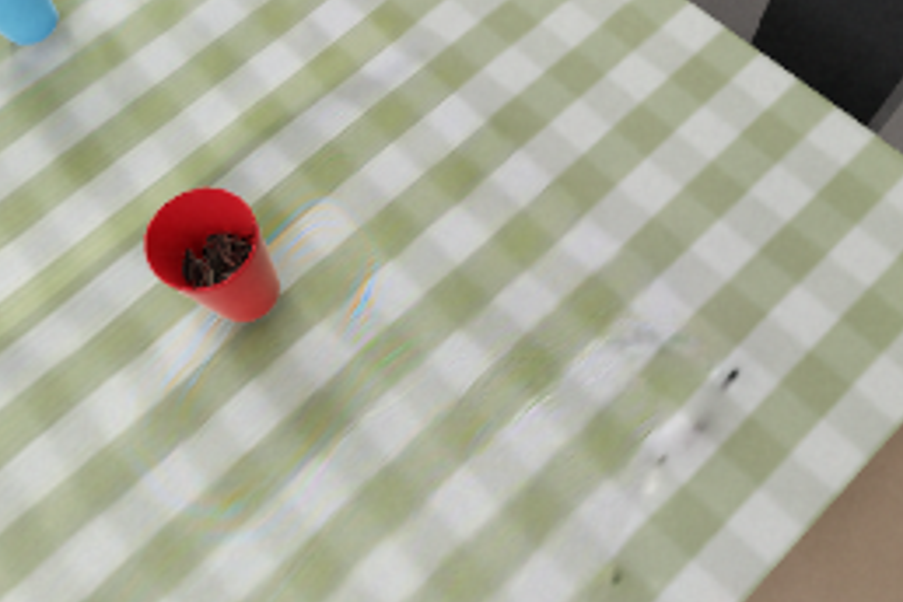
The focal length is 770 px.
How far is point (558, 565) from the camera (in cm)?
46.5
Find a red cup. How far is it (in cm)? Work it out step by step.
Pixel: (239, 292)
Edges: (155, 213), (279, 284)
Span in pixels = sqrt((279 - 155)^2 + (284 - 213)^2) = 143 px
Actual span: about 8.6 cm
Distance from the camera = focal length * actual span / span in pixels = 770 * 8.6 / 143 = 46.3 cm
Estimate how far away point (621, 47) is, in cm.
58.1
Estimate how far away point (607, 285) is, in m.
0.52
